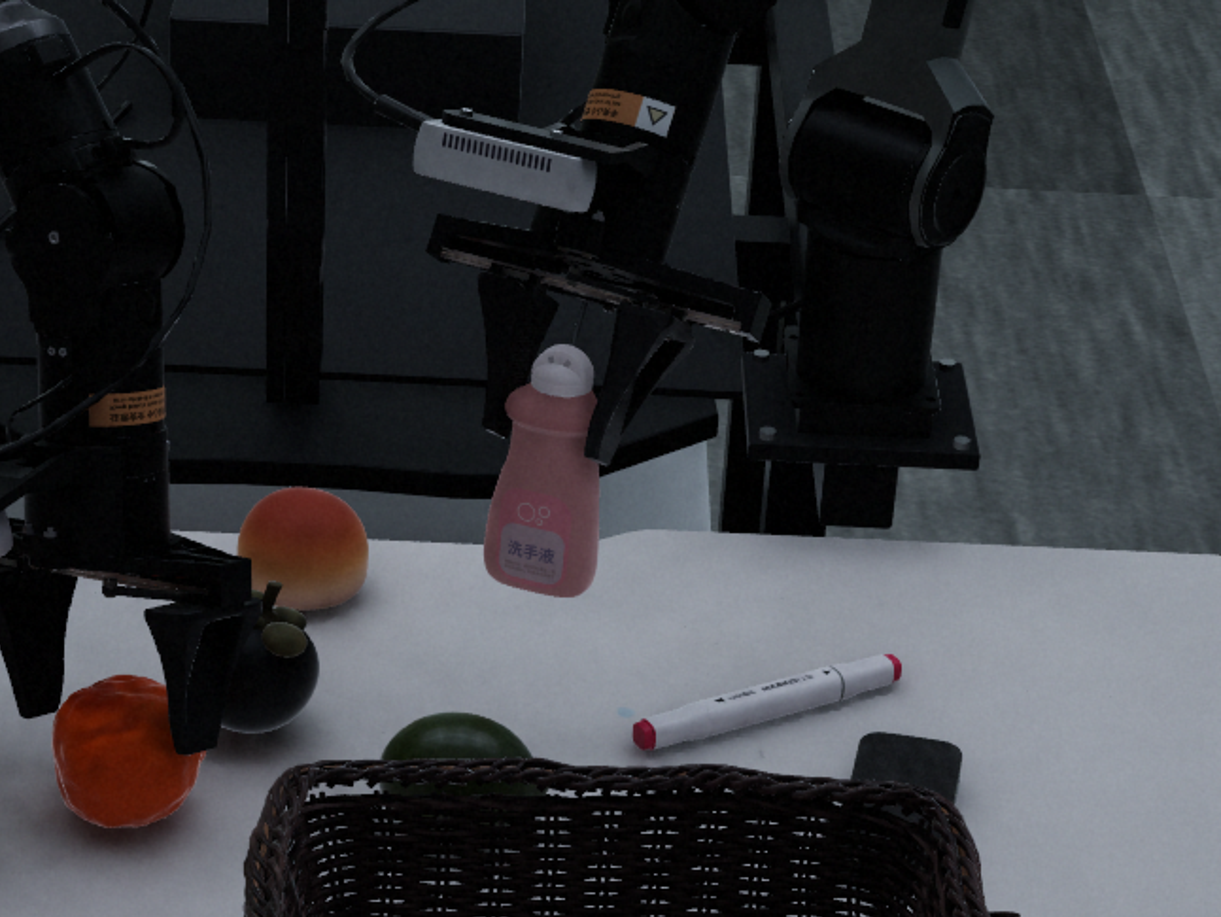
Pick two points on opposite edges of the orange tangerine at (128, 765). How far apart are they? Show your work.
Physical size ≈ 6.9 cm
Edge pixels: (89, 686), (156, 820)
Apparent size = √((156 - 89)² + (820 - 686)²) = 150 px
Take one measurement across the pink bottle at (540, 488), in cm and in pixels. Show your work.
Physical size ≈ 4.8 cm
Edge pixels: (497, 482), (598, 498)
Apparent size = √((598 - 497)² + (498 - 482)²) = 102 px
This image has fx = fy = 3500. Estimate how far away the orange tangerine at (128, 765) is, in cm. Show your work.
Distance from the camera = focal length × physical size / apparent size = 3500 × 6.9 / 150 = 161.0 cm
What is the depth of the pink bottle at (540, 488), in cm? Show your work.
Distance from the camera = focal length × physical size / apparent size = 3500 × 4.8 / 102 = 164.7 cm
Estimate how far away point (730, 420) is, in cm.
270.5
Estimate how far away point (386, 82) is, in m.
2.29
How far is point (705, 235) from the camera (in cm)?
218.1
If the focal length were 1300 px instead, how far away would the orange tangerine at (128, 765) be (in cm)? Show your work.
Distance from the camera = focal length × physical size / apparent size = 1300 × 6.9 / 150 = 59.8 cm
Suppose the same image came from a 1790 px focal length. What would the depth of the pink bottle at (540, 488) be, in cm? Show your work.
Distance from the camera = focal length × physical size / apparent size = 1790 × 4.8 / 102 = 84.2 cm
